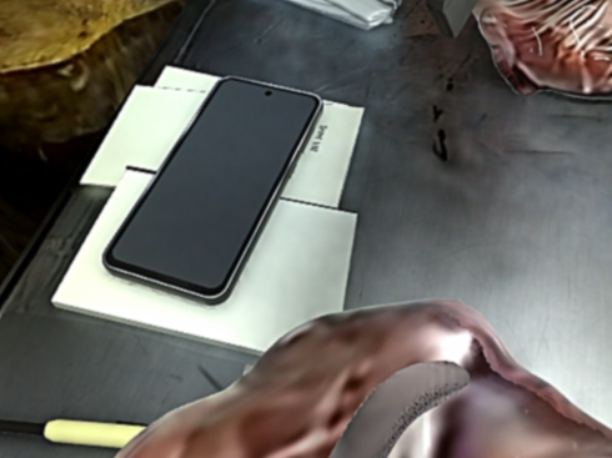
**What's the distance to the black smartphone at (211, 159) from the camera position, in centimeters?**
Approx. 39.3 cm.

**hey which is further back, the pale yellow rod at (64, 431) or the spot at pixel (600, 444)**
The pale yellow rod at (64, 431).

**depth of the spot at pixel (99, 189)
Measure in centimeters.**
Approx. 40.7 cm.

**What's the depth of the spot at pixel (44, 273) in this frame, in centimeters?**
Approx. 36.9 cm.

**Which is farther from the spot the photo was taken from, the spot at pixel (154, 156) or the spot at pixel (538, 438)?**
The spot at pixel (154, 156).

**How far away from the viewer does the spot at pixel (370, 231) sit, in centimeters?**
Approx. 37.6 cm.

